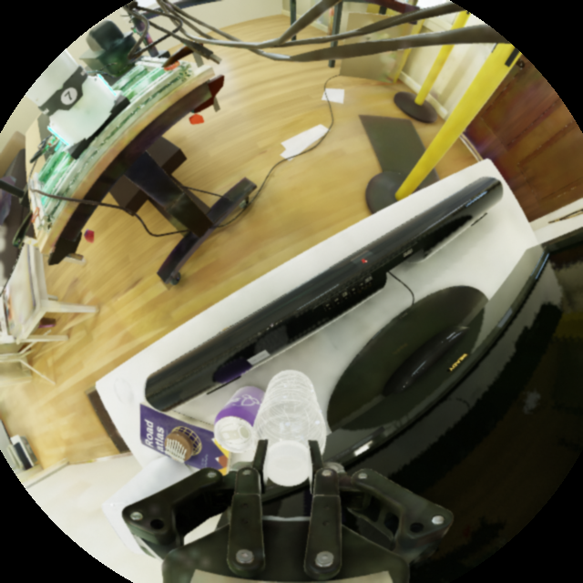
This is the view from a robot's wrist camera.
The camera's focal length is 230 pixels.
Relative to the fingertips, is the clear plastic water bottle at (291, 398) or the black soundbar at (460, 209) nearer?
a) the clear plastic water bottle b) the black soundbar
=> a
